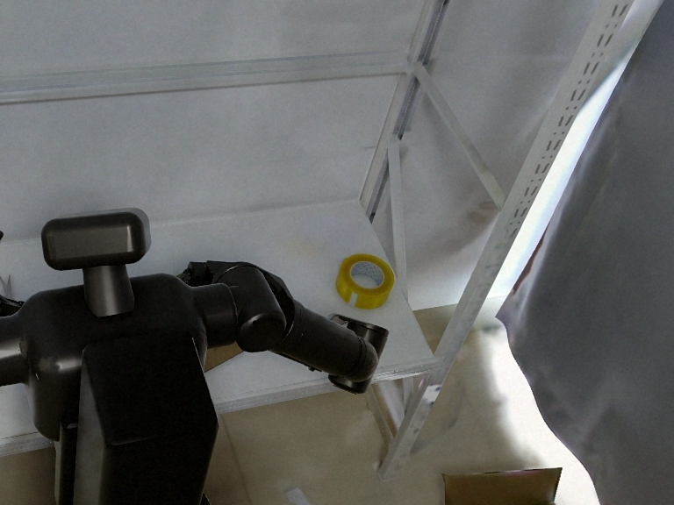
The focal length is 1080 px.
Which is farther out, the point at [69, 334] or the yellow tape roll seen at [379, 269]?

The yellow tape roll seen at [379, 269] lies farther out.

What's the range from the camera to the point at [199, 319]?

The depth is 1.63 meters.

Determine the distance from the yellow tape roll seen at [379, 269] to the point at [107, 362].

Close to 1.15 meters.

